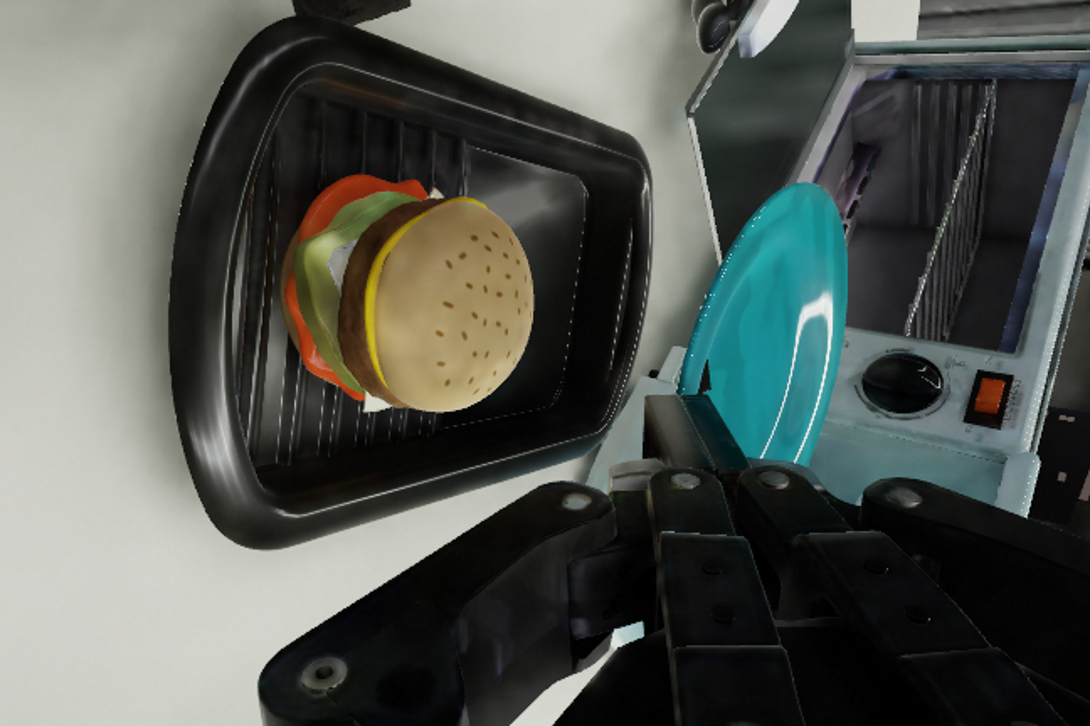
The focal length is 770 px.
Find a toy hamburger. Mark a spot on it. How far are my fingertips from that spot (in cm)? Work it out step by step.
Where the fingertips would meet: at (672, 436), depth ~ 17.0 cm
Toy hamburger: at (433, 278), depth ~ 21.7 cm
Ahead = object depth - fingertip depth = 21.7 - 17.0 = 4.7 cm
Right of the fingertips ~ -5.8 cm
Down from the fingertips ~ -4.0 cm
Total distance = sqrt(ahead**2 + right**2 + down**2) = sqrt(4.7**2 + (-5.8)**2 + (-4.0)**2) = 8.5 cm
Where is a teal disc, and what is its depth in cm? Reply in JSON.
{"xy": [759, 341], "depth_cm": 20.9}
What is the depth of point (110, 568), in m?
0.220
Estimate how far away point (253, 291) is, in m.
0.235
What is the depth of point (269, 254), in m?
0.237
